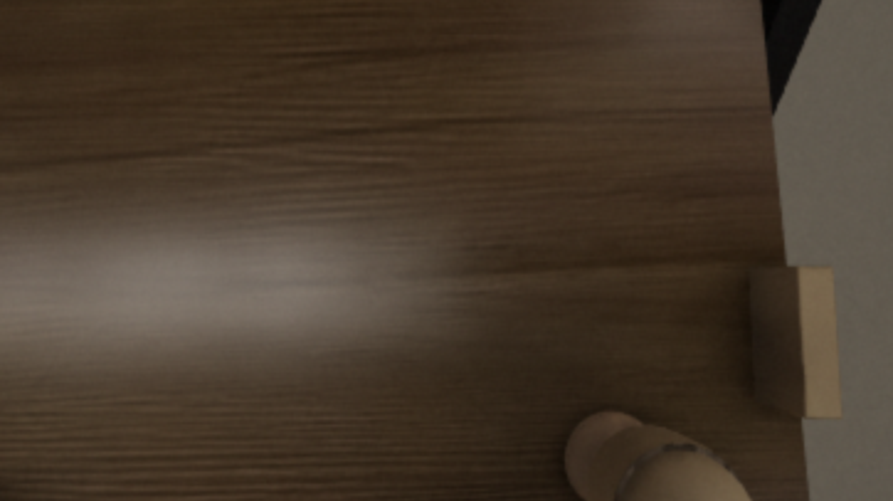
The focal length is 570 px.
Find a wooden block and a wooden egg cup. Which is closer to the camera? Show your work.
Wooden block: at (810, 312), depth ≈ 22.7 cm
Wooden egg cup: at (615, 452), depth ≈ 20.3 cm
Comparison: 20.3 < 22.7
Closer: wooden egg cup
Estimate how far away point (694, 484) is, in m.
0.178
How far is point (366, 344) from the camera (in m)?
0.250
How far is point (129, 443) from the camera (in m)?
0.243
